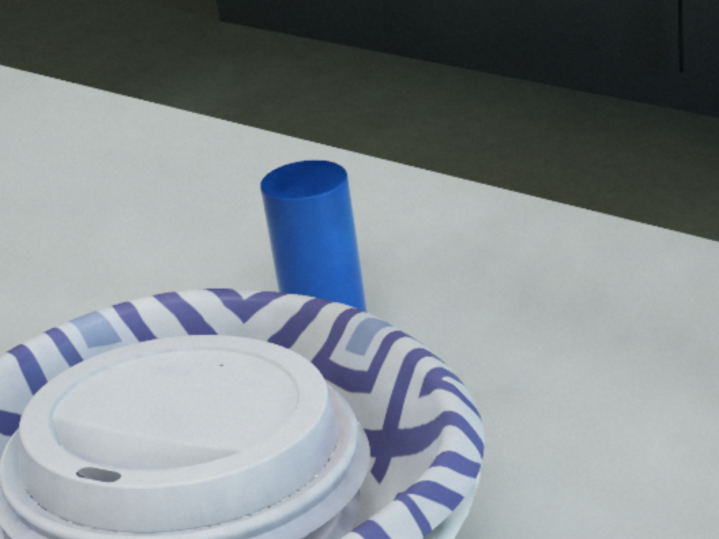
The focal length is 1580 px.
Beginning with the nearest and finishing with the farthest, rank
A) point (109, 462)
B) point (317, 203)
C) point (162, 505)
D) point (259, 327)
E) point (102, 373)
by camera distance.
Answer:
point (162, 505) < point (109, 462) < point (102, 373) < point (259, 327) < point (317, 203)

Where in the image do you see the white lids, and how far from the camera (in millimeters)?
(238, 474), 360 millimeters

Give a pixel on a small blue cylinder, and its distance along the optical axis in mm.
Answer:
(323,245), 523 mm

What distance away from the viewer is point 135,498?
14.05 inches

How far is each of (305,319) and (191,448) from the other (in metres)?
0.078

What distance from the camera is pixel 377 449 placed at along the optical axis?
16.46 inches

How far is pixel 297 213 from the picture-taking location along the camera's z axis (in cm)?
51.7

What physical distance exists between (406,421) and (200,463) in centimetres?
6.0

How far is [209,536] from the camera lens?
35.5 centimetres

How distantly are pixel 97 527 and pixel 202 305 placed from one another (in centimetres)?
9.8

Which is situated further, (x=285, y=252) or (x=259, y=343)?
(x=285, y=252)

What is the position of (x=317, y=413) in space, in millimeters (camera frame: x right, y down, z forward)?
(-10, 35, 381)

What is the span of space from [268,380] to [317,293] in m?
0.132

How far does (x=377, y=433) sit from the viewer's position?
418mm

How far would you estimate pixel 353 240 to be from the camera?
533mm

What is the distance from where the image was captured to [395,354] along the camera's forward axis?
412 millimetres

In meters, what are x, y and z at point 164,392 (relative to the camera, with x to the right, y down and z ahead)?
(-0.049, 0.031, 0.399)

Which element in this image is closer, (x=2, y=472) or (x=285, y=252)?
(x=2, y=472)

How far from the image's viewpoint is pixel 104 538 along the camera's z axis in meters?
0.357
